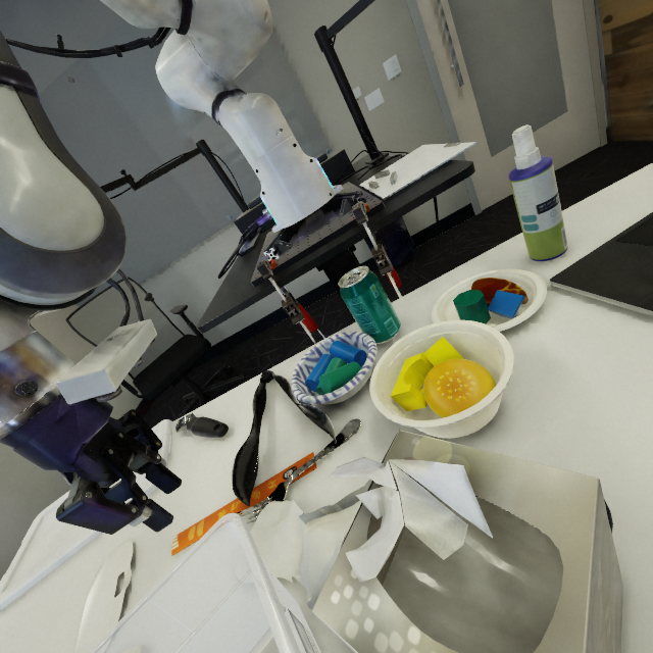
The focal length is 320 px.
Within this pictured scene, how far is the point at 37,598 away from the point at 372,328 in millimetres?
662

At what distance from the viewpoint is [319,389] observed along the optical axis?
0.478 metres

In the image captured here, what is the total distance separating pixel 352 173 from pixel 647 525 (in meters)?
1.114

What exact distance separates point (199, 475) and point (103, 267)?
389mm

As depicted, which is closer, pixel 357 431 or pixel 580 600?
pixel 580 600

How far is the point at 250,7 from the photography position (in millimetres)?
510

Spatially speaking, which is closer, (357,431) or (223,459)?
(357,431)

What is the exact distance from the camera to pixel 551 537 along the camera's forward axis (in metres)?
0.139

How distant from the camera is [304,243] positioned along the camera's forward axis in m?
0.670

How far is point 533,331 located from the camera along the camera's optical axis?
1.296ft

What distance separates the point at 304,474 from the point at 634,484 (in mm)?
313

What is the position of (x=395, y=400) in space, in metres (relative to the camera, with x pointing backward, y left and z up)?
(-0.375, -0.080, -0.086)

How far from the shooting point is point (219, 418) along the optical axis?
62.1 cm

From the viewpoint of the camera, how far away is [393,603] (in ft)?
0.492

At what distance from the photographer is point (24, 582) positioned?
0.516m

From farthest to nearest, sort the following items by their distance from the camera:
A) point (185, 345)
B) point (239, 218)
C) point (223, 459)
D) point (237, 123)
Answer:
1. point (185, 345)
2. point (239, 218)
3. point (237, 123)
4. point (223, 459)

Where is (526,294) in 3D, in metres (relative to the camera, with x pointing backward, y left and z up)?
(-0.444, -0.278, 0.045)
